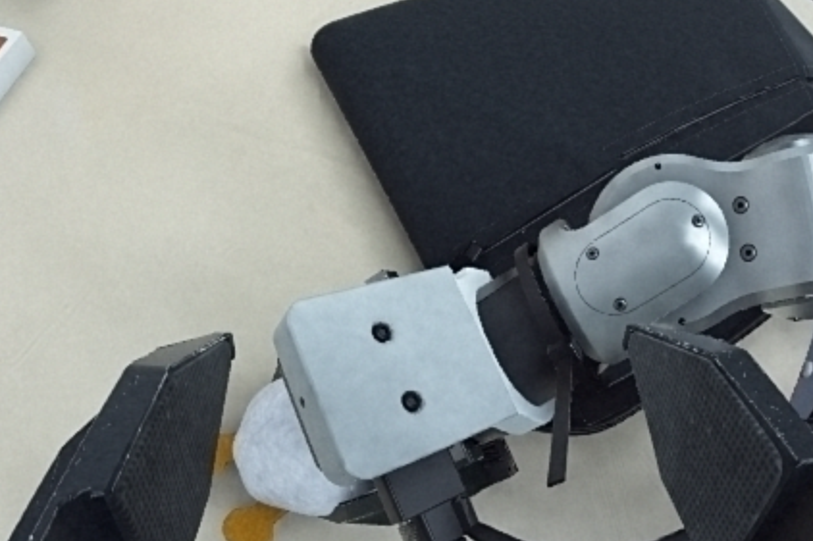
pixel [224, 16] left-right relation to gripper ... left
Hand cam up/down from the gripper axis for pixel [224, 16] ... up
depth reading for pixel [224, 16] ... 15.6 inches
